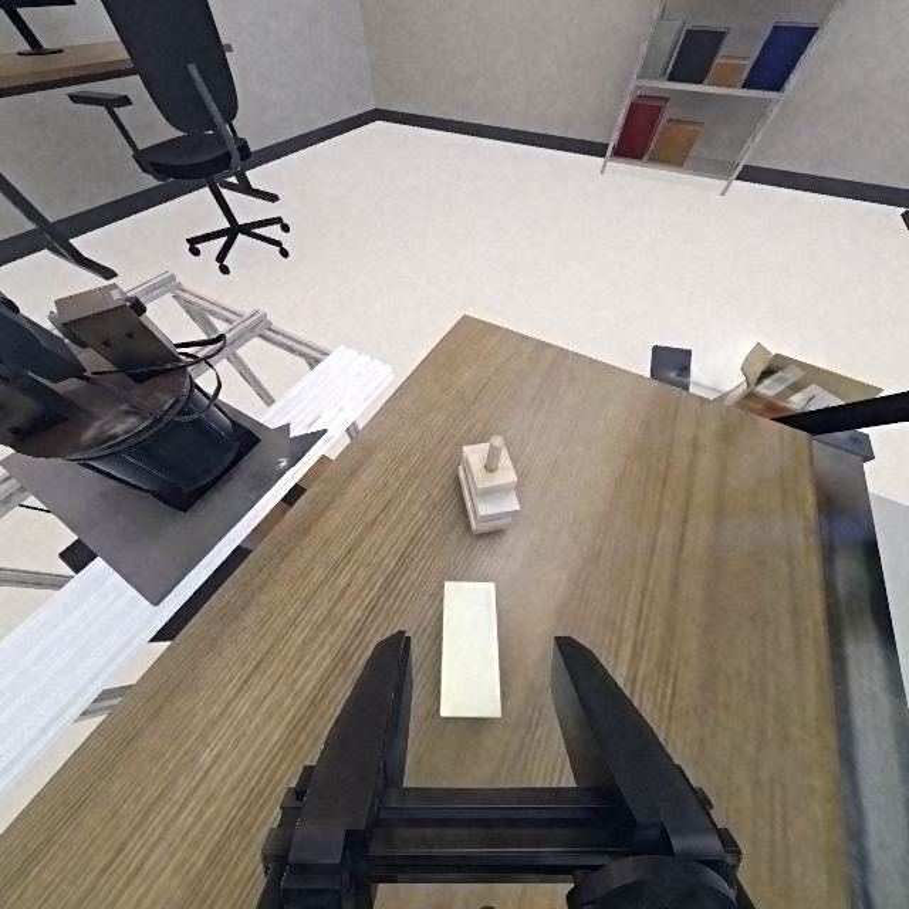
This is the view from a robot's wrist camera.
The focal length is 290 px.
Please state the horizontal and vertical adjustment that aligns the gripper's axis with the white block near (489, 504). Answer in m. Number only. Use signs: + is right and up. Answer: +0.015, +0.017
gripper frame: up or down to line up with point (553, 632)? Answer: down
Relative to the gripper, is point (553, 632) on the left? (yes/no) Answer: No
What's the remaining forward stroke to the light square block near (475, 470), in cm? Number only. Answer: 10.9
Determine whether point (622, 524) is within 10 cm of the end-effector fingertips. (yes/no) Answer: No
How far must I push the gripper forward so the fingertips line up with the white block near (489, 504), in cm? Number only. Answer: 10.7
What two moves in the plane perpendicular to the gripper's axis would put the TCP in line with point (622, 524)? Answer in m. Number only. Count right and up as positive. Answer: +0.134, -0.015
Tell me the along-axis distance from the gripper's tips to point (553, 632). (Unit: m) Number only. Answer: 0.086
